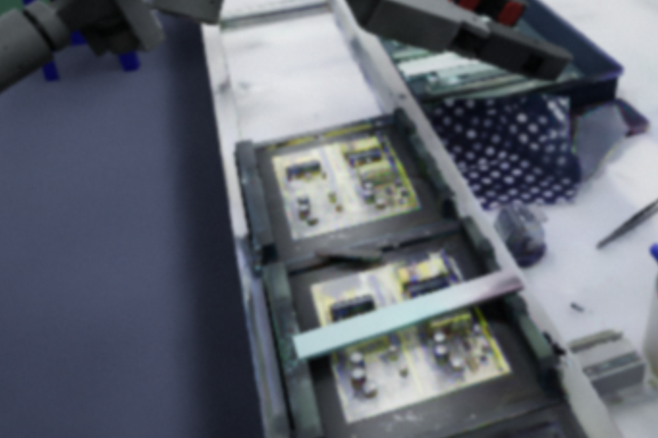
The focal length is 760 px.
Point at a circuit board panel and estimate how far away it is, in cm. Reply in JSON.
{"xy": [377, 188], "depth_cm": 78.3}
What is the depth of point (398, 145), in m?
0.85
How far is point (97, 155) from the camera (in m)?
2.41
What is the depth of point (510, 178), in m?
0.89
